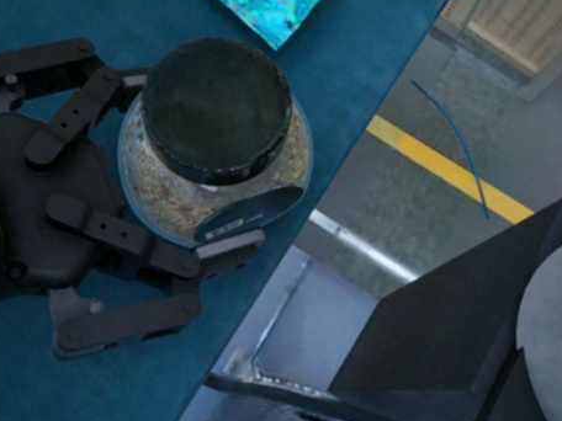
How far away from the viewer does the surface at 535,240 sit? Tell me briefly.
It's roughly 372 millimeters from the lens.
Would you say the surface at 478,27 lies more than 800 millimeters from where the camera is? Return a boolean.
True
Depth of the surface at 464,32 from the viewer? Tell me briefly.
The depth is 1257 millimeters.
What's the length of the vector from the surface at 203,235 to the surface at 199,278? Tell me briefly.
About 33 millimeters, straight-line.
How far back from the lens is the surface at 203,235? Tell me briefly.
Its depth is about 288 millimeters.
